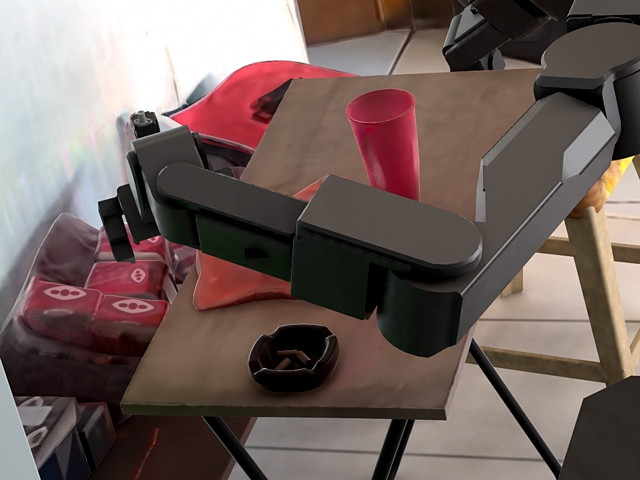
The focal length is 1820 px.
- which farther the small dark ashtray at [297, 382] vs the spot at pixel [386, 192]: The small dark ashtray at [297, 382].
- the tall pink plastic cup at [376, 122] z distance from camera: 2.2 m.
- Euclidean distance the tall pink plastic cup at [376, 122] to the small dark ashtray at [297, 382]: 0.4 m.
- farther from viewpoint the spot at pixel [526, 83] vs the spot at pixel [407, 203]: The spot at pixel [526, 83].
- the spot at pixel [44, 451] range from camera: 2.4 m.
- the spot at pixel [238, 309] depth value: 2.2 m.
